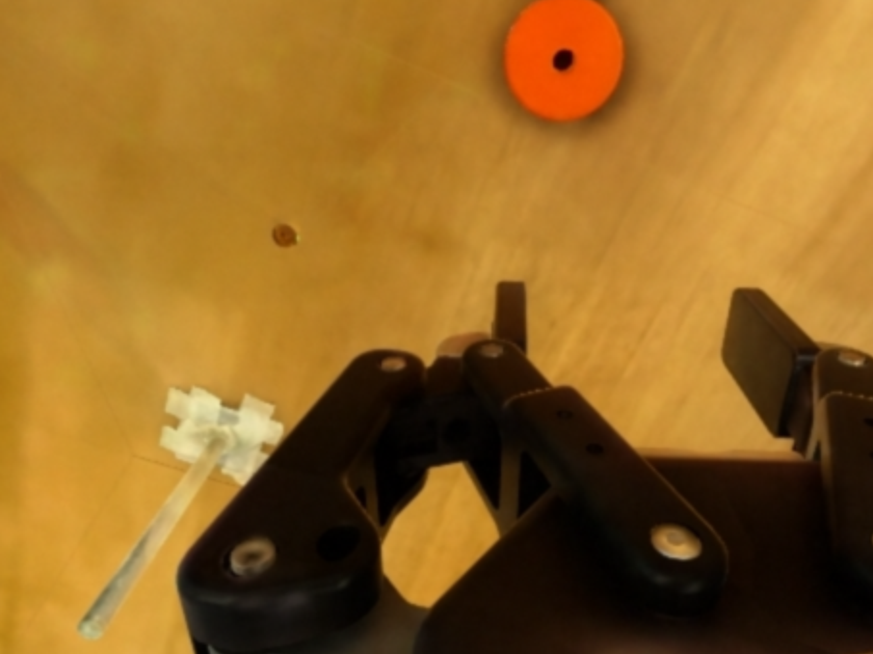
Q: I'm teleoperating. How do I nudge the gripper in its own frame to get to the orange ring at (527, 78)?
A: left by 1.0 inches, up by 2.2 inches, forward by 2.2 inches
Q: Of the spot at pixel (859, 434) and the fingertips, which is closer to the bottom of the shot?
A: the spot at pixel (859, 434)
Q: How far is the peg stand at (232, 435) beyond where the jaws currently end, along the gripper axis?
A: 2.7 inches
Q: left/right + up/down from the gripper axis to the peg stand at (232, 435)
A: left by 5.9 inches, down by 3.6 inches
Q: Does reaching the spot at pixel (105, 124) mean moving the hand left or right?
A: left
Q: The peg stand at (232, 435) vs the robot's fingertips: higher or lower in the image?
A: lower
